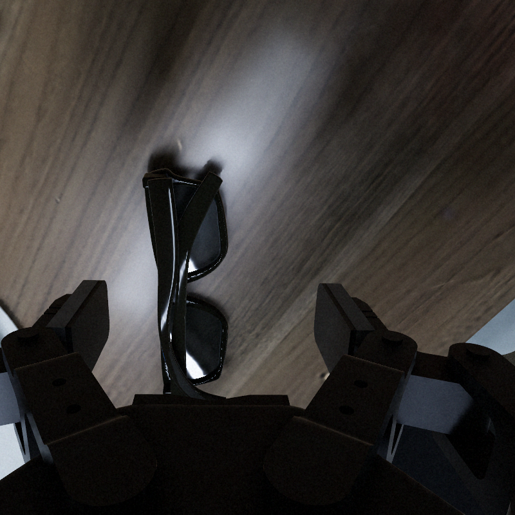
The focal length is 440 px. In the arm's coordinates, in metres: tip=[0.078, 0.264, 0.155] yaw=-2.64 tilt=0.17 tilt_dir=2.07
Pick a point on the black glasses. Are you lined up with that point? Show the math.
Black glasses: at (185, 245)
Where the gripper would land: (214, 214)
Gap right in the image ≈ -0.014 m
Gap up in the image ≈ -0.008 m
Image right, in the arm's axes = (cos(yaw), sin(yaw)) = (cos(-2.64), sin(-2.64)) = (-0.877, -0.481)
Image up, in the arm's axes = (-sin(yaw), cos(yaw)) = (0.481, -0.877)
Move = gap right · image right + gap up · image up = -0.014 · (-0.877, -0.481) + (-0.008) · (0.481, -0.877) = (0.008, 0.014) m
Target = tip + move = (0.078, 0.264) + (0.008, 0.014) = (0.086, 0.278) m
Distance to move = √(0.008² + 0.014²) = 0.016 m
Lined up (within 0.02 m)? 0.016 < 0.02, so yes
